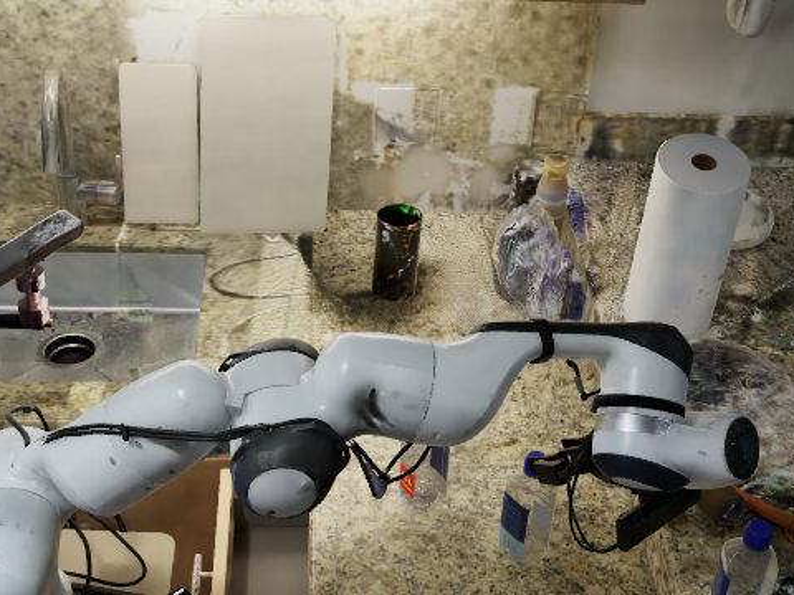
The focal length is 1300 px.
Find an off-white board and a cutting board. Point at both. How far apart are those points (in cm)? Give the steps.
Off-white board: at (164, 194), depth ≈ 241.0 cm
Cutting board: at (270, 133), depth ≈ 234.8 cm
Offset across the image ≈ 23.0 cm
Depth offset = 241.0 - 234.8 = 6.2 cm
Straight-line distance = sqrt(offset across the image^2 + depth offset^2) = sqrt(23.0^2 + 6.2^2) = 23.8 cm
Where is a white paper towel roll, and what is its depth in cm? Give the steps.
Pixel: (710, 209)
Opposite edges: (641, 222), (730, 246)
Size in pixels = sqrt((730 - 641)^2 + (246 - 222)^2) = 92 px
Physical size ≈ 13.9 cm
Distance from the camera = focal length * physical size / size in pixels = 1300 * 13.9 / 92 = 196.4 cm
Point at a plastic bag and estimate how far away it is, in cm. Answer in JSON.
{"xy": [540, 253], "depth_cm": 216.5}
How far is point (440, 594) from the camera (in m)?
1.765
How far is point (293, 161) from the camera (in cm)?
237.7
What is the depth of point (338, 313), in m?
2.253
